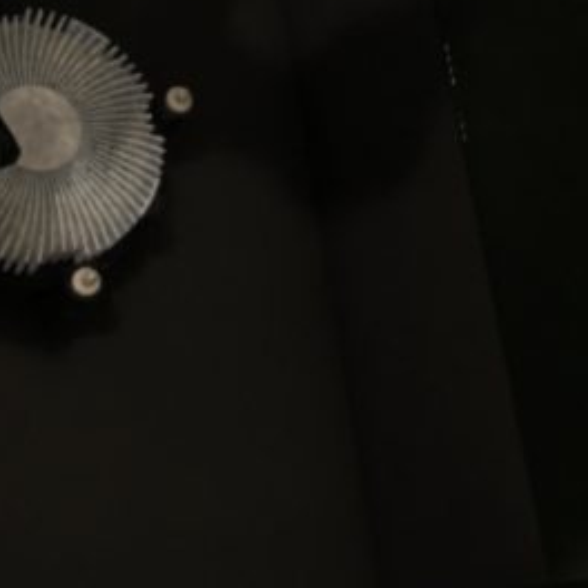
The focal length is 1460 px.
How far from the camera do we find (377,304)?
513 mm

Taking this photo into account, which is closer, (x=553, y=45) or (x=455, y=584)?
(x=553, y=45)

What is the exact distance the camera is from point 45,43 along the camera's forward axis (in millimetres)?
479

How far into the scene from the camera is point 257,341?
531 mm

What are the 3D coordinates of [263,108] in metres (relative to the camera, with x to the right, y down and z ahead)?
(-0.012, -0.072, 0.558)

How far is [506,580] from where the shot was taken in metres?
0.45

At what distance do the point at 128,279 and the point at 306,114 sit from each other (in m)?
0.10

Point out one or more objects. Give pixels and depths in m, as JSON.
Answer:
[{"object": "silver finned heatsink", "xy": [76, 168], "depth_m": 0.469}]

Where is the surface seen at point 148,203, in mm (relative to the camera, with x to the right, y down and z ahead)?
(-48, -30, 476)

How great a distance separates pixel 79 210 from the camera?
0.47m

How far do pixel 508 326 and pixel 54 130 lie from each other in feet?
0.52

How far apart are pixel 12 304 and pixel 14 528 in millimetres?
76

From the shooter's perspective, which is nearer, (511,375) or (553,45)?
(553,45)

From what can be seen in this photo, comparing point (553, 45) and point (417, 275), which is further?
point (417, 275)

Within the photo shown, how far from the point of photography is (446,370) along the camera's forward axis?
47.2cm

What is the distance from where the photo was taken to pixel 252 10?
568mm

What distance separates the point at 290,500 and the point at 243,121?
0.14m

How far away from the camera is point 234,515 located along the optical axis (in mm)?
510
